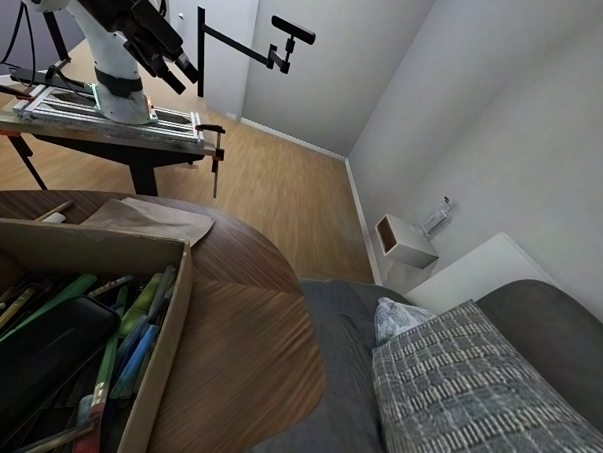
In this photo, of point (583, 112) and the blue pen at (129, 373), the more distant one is point (583, 112).
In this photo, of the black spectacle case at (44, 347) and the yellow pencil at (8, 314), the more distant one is the yellow pencil.
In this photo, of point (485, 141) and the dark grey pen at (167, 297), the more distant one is point (485, 141).
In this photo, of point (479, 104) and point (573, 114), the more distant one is point (479, 104).
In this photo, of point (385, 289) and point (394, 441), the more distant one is point (385, 289).
